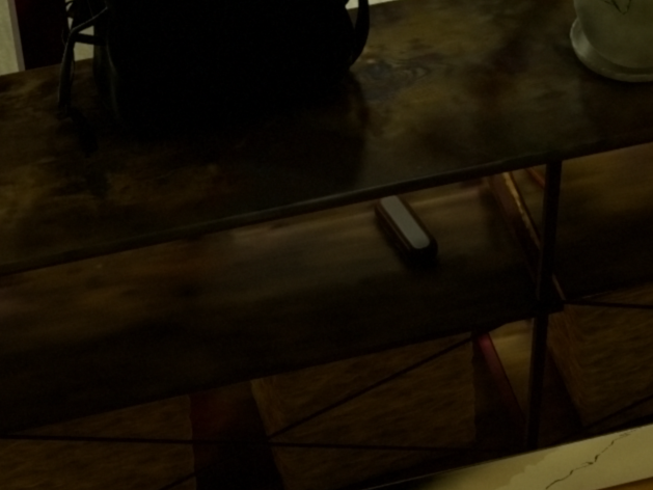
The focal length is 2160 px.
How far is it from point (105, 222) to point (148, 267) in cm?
38.8

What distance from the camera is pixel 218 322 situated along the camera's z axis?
307.4cm

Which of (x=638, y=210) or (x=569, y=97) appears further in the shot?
(x=638, y=210)

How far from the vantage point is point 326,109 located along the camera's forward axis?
2903 mm

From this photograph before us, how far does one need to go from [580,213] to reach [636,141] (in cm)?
32.2

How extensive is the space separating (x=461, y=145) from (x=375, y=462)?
0.647 meters

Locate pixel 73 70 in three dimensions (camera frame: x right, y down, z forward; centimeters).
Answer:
(-33.9, -23.4, 290.2)

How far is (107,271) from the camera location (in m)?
3.149

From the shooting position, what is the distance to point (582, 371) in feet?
10.716

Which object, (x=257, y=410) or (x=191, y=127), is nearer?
(x=191, y=127)

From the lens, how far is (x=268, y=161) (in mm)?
2838

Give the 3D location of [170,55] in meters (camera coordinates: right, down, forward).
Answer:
(-0.199, -0.242, 2.762)

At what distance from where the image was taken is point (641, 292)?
3172 mm

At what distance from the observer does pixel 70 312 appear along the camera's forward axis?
3.095 meters

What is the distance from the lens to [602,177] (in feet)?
10.595

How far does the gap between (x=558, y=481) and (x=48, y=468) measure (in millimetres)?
798

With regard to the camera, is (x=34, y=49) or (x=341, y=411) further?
(x=34, y=49)
